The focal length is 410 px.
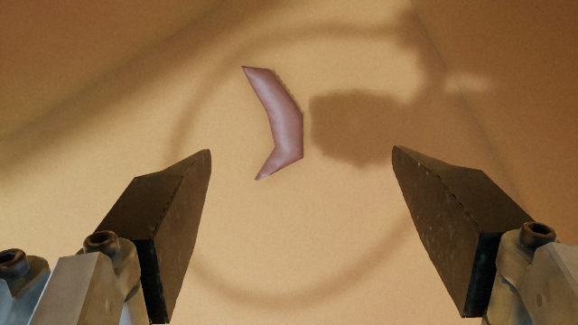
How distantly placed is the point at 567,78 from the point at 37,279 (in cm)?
18.0

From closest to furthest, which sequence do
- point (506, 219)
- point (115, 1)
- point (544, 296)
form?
point (544, 296) < point (506, 219) < point (115, 1)

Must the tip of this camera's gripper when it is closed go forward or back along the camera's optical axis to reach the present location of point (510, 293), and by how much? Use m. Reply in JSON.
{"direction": "back", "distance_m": 0.066}

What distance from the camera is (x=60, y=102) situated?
23.7 cm

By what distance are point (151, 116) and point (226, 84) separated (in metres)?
0.048

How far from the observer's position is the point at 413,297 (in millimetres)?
254

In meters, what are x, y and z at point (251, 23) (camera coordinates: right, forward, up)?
(-0.022, 0.237, 0.081)

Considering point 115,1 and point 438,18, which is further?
point 438,18

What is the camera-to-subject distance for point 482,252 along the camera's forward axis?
75mm

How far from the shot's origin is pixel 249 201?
0.808ft

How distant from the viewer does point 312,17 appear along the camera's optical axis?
238 millimetres

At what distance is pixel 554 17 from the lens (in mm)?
145

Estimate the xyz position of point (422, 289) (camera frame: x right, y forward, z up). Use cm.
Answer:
(8.3, 25.4, -7.9)

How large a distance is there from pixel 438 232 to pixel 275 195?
0.159m

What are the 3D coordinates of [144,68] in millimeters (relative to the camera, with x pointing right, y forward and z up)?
(-85, 238, 55)

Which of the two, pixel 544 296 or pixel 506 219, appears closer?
pixel 544 296

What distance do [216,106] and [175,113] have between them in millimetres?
24

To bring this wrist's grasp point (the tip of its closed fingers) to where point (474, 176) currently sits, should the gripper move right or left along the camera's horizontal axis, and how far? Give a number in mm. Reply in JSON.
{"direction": "right", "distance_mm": 39}

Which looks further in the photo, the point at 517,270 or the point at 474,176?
the point at 474,176

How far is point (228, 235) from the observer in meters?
0.248

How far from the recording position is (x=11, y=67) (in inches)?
6.56

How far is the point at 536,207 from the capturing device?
23.8cm

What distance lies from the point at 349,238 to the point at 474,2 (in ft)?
0.474

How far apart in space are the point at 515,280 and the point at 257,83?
188mm

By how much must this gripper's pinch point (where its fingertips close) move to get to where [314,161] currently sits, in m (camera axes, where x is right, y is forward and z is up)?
(0.011, 0.112, -0.002)

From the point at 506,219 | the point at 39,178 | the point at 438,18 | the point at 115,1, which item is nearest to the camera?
the point at 506,219

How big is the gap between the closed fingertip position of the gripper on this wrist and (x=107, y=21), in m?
0.111
